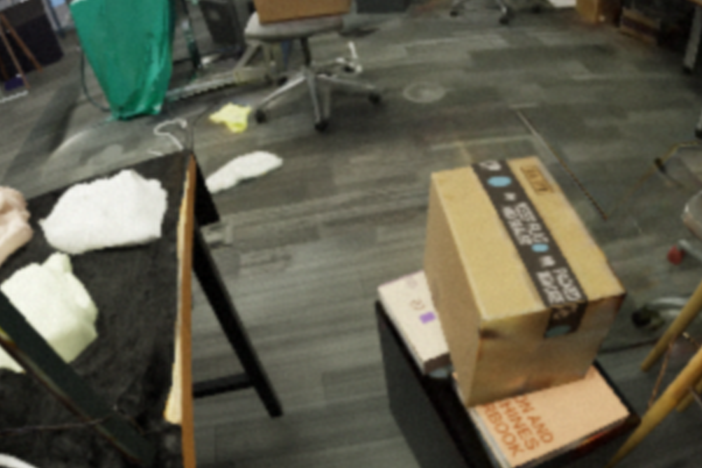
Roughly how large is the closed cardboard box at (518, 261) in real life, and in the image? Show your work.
Physical size: about 40.1 cm
Endpoints: (490, 161), (554, 386)
Size in the image = sqrt((554 - 490)^2 + (386 - 161)^2) = 234 px
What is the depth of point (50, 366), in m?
0.34
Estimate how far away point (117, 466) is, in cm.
48.2
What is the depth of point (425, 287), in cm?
101.6
